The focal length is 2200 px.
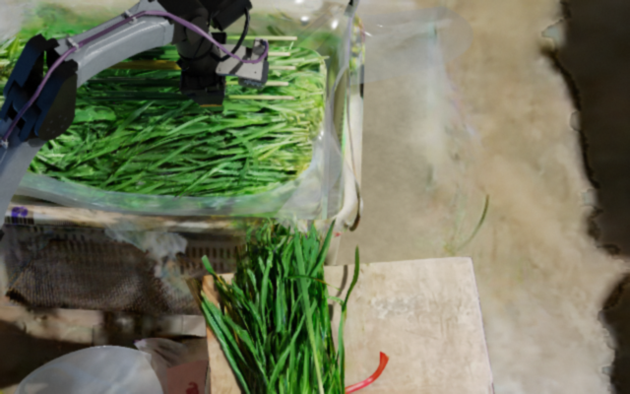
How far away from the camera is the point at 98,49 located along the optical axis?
3.121 metres

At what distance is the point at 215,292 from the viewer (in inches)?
134.06

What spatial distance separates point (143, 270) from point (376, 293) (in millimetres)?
477

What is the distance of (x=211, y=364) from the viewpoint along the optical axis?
3333mm

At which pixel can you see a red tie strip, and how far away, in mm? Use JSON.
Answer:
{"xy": [355, 387], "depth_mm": 3309}

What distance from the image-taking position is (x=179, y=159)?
348.2cm

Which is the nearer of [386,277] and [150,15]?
[150,15]

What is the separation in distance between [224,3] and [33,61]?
1.050 feet

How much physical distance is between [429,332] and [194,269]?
49.6 cm

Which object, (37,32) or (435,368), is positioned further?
(37,32)

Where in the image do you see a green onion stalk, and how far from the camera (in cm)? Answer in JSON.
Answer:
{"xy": [160, 65], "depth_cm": 349.7}

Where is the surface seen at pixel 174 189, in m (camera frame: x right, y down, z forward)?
(-0.221, -0.012, 3.468)

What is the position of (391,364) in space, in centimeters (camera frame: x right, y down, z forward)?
(11.6, 25.5, 334.0)

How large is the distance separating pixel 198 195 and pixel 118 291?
35.0 cm

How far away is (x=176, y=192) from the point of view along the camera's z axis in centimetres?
349.2

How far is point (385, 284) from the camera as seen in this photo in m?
3.420

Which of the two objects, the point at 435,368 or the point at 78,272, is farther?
the point at 78,272

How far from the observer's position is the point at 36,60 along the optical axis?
3.141 metres

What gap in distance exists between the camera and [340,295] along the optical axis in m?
3.406
